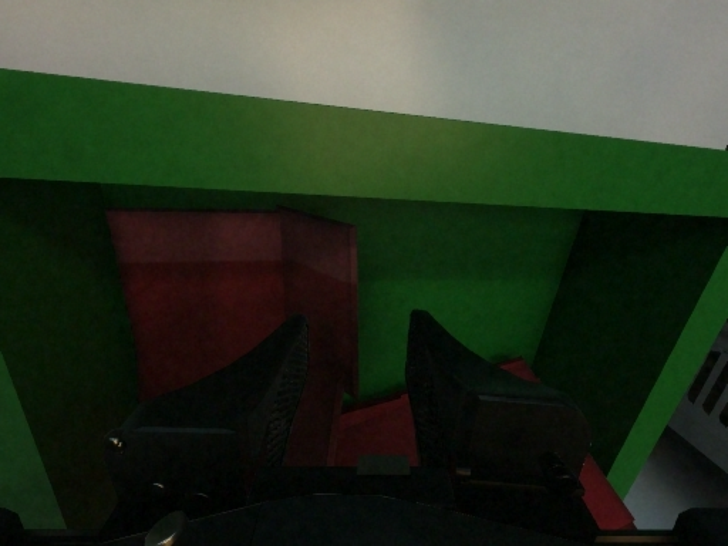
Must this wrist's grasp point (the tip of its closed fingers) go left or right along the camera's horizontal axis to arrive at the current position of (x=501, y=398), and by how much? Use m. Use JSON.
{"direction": "right", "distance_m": 0.028}

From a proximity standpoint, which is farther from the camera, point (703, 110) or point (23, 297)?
point (703, 110)

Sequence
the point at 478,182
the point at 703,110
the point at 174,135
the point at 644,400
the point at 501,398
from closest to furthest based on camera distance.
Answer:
the point at 501,398
the point at 174,135
the point at 478,182
the point at 644,400
the point at 703,110

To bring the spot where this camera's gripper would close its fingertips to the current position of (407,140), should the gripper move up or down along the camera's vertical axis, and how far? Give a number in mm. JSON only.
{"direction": "up", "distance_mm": 60}

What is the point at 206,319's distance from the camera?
169 mm

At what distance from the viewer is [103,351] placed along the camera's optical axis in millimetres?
144

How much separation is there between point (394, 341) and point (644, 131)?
17.9 cm

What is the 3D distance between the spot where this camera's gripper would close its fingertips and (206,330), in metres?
0.083

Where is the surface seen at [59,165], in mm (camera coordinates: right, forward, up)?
(-69, 79, 24)

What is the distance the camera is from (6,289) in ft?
0.309

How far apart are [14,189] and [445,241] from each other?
6.55 inches

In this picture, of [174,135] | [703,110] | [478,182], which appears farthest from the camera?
[703,110]

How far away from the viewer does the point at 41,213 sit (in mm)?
108

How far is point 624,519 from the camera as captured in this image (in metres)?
0.161

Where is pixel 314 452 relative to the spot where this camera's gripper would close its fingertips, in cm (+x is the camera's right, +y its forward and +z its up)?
(-2.0, 3.0, -6.1)

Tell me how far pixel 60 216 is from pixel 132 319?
6.0 centimetres

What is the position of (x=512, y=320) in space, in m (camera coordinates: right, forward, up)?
(0.093, 0.216, -0.030)

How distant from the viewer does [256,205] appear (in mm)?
157

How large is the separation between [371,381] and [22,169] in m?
0.182

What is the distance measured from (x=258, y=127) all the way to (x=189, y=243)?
8.9cm

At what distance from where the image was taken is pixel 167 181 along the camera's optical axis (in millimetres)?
84

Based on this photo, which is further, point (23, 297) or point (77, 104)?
point (23, 297)

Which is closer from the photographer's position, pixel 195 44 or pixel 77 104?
pixel 77 104

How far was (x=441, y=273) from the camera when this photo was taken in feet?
0.629

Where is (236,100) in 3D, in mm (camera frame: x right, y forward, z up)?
(-30, 81, 40)

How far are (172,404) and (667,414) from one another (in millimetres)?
216

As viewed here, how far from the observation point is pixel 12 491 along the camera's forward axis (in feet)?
0.362
